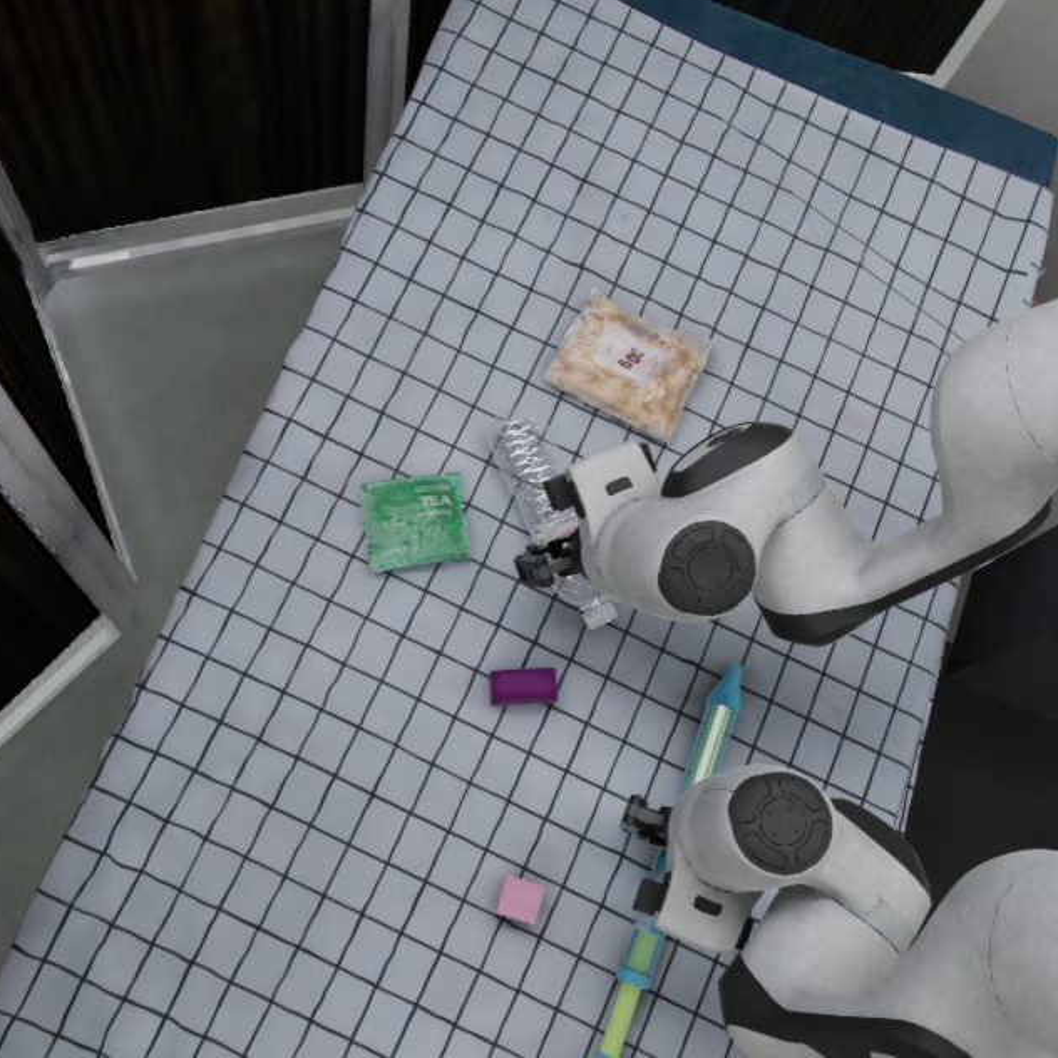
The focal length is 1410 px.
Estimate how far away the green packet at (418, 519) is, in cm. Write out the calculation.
Actual size ~ 9.7 cm
Edge pixels: (363, 528), (463, 513)
Size in pixels = sqrt((463 - 363)**2 + (528 - 513)**2) = 101 px
Distance from the camera = focal length * actual size / size in pixels = 1410 * 9.7 / 101 = 135.4 cm
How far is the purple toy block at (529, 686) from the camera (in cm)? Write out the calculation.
Actual size ~ 6.3 cm
Edge pixels: (489, 688), (557, 685)
Size in pixels = sqrt((557 - 489)**2 + (688 - 685)**2) = 68 px
Distance from the camera = focal length * actual size / size in pixels = 1410 * 6.3 / 68 = 130.6 cm
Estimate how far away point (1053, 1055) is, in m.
0.747
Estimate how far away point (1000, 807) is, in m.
1.855
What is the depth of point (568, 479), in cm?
114.1
